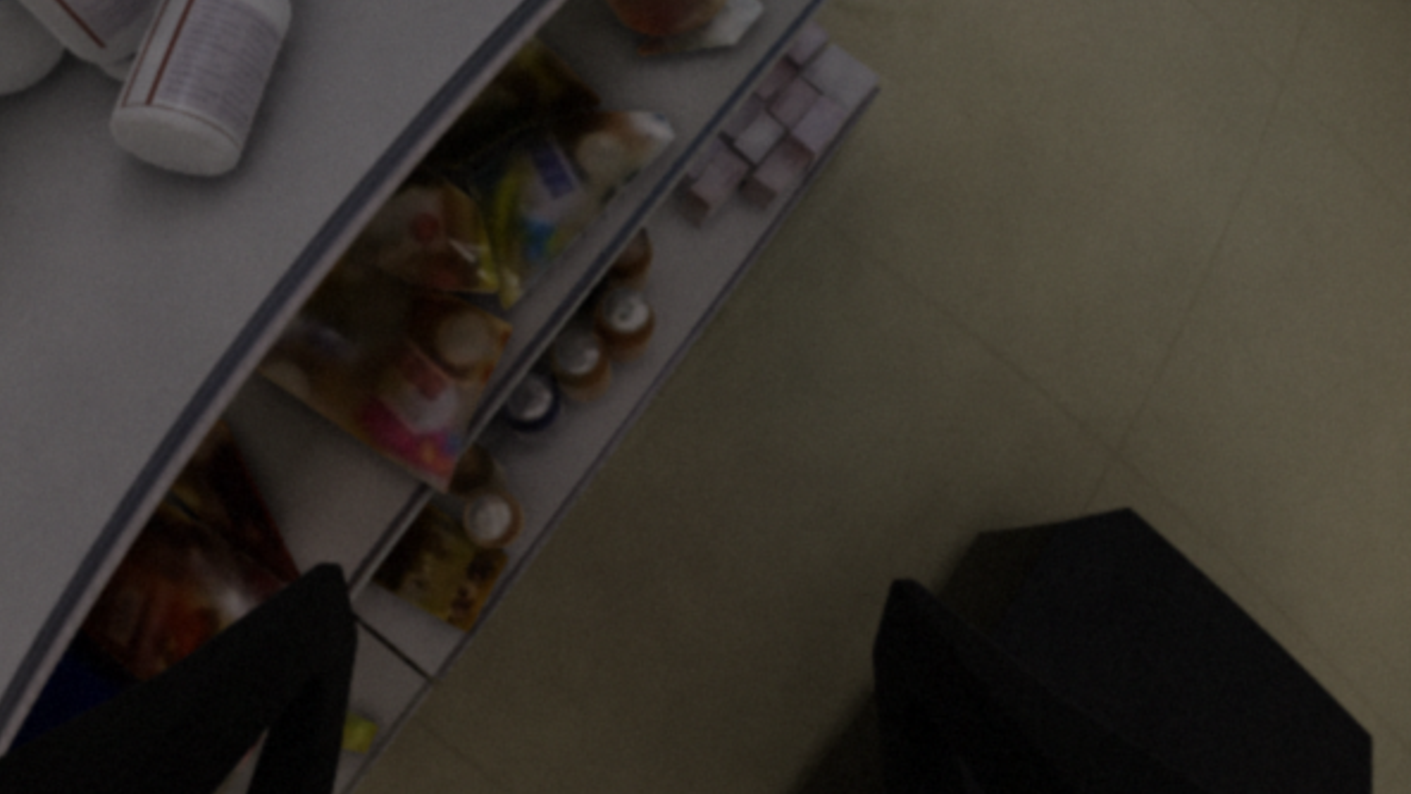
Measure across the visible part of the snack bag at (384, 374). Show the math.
Physical size: about 11.6 cm
Edge pixels: (349, 431), (438, 288)
Apparent size = sqrt((438 - 349)^2 + (431 - 288)^2) = 168 px
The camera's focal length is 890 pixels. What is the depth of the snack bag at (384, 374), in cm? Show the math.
Distance = focal length * physical size / apparent size = 890 * 11.6 / 168 = 61.5 cm
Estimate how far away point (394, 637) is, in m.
0.942
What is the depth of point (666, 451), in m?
1.052
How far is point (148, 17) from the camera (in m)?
0.261
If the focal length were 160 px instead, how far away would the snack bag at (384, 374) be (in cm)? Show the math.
Distance = focal length * physical size / apparent size = 160 * 11.6 / 168 = 11.0 cm
